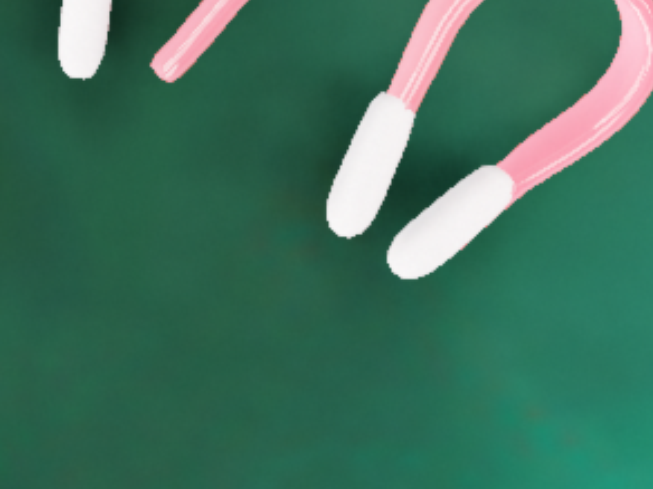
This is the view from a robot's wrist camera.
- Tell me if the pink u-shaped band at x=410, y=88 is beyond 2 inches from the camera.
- Yes.
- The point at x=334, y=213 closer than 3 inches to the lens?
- No.
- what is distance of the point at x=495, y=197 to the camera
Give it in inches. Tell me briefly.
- I'd say 6.0 inches.
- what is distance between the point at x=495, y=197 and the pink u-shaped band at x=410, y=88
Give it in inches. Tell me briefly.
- Roughly 0.6 inches.
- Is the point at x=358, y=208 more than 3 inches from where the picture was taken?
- Yes.
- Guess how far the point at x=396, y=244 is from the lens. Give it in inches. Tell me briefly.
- Looks like 6.1 inches.
